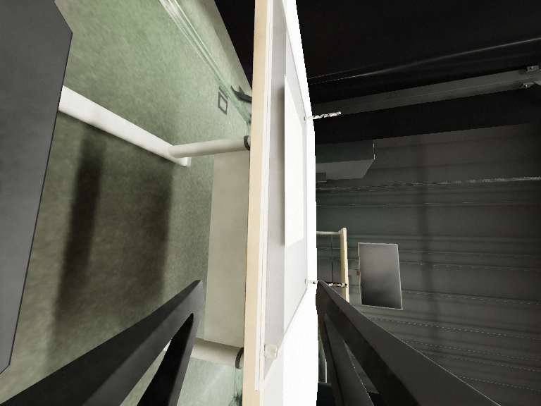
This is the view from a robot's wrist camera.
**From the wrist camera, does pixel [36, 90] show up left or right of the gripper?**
left

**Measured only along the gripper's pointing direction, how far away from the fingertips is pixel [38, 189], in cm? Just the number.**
18.9

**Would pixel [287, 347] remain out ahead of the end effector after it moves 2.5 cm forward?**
Yes.

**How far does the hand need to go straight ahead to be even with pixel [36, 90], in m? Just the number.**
0.240

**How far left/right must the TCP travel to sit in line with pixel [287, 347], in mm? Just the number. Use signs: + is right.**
24

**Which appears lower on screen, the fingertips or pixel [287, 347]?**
Pixel [287, 347].

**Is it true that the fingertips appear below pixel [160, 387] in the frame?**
No.

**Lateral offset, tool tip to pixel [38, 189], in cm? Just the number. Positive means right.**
-31.4

